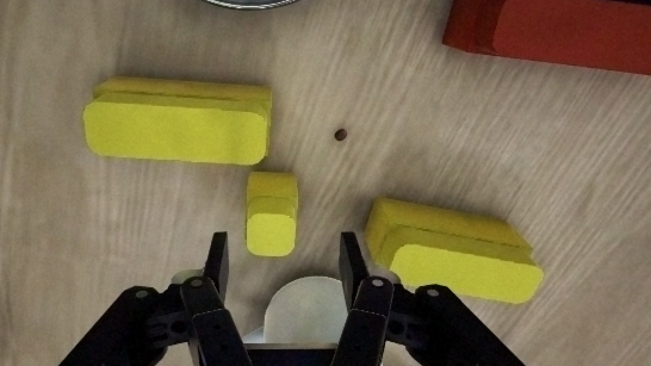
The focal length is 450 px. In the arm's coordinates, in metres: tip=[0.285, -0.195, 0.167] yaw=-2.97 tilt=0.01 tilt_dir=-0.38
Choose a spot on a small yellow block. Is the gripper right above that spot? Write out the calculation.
Small yellow block: at (271, 191)
Where the gripper would land: (281, 171)
Error right in the picture: about -0.007 m
Error up in the picture: about 0.000 m
Picture right, in the arm's axes = (cos(yaw), sin(yaw)) = (cos(-2.97), sin(-2.97)) = (-0.985, -0.171)
Picture up, in the arm's axes = (-sin(yaw), cos(yaw)) = (0.171, -0.985)
Move = error right * picture right + error up * picture up = -0.007 * (-0.985, -0.171) + 0.000 * (0.171, -0.985) = (0.007, 0.001) m
New position = tip + move = (0.285, -0.195) + (0.007, 0.001) = (0.292, -0.194) m
Length of the move = sqrt(0.007^2 + 0.001^2) = 0.007 m
Lined up (within 0.02 m)? 0.007 < 0.02, so yes
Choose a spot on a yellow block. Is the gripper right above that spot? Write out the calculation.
Yellow block: at (485, 256)
Where the gripper would land: (281, 171)
Error right in the picture: about 0.117 m
Error up in the picture: about -0.028 m
Picture right, in the arm's axes = (cos(yaw), sin(yaw)) = (cos(-2.97), sin(-2.97)) = (-0.985, -0.171)
Picture up, in the arm's axes = (-sin(yaw), cos(yaw)) = (0.171, -0.985)
Move = error right * picture right + error up * picture up = 0.117 * (-0.985, -0.171) + (-0.028) * (0.171, -0.985) = (-0.120, 0.008) m
New position = tip + move = (0.285, -0.195) + (-0.120, 0.008) = (0.165, -0.187) m
Length of the move = sqrt((-0.120)^2 + 0.008^2) = 0.120 m
Lined up (within 0.02 m)? 0.120 >= 0.02, so no
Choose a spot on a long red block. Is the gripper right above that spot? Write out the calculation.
Long red block: at (485, 12)
Where the gripper would land: (281, 171)
Error right in the picture: about 0.095 m
Error up in the picture: about 0.098 m
Picture right, in the arm's axes = (cos(yaw), sin(yaw)) = (cos(-2.97), sin(-2.97)) = (-0.985, -0.171)
Picture up, in the arm's axes = (-sin(yaw), cos(yaw)) = (0.171, -0.985)
Move = error right * picture right + error up * picture up = 0.095 * (-0.985, -0.171) + 0.098 * (0.171, -0.985) = (-0.077, -0.113) m
New position = tip + move = (0.285, -0.195) + (-0.077, -0.113) = (0.208, -0.308) m
Length of the move = sqrt((-0.077)^2 + (-0.113)^2) = 0.137 m
Lined up (within 0.02 m)? 0.137 >= 0.02, so no
